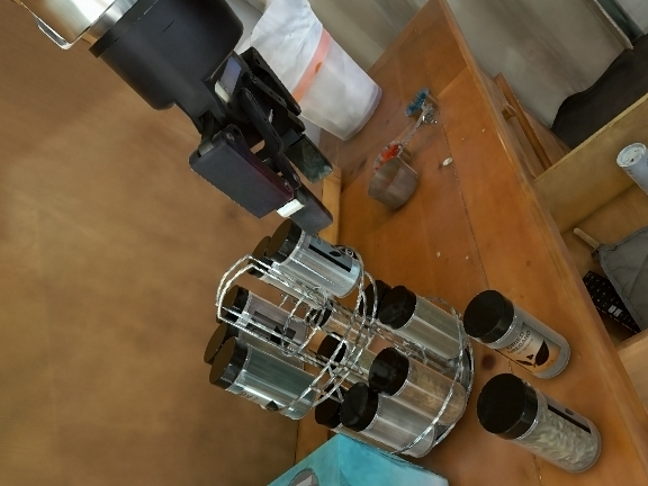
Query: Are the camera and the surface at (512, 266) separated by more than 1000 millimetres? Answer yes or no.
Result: no
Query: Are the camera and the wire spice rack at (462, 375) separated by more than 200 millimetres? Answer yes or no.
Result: yes
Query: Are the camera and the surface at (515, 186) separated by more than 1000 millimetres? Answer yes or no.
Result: no
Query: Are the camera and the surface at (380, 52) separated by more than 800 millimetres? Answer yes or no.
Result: yes
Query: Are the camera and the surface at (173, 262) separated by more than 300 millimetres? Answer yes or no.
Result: yes
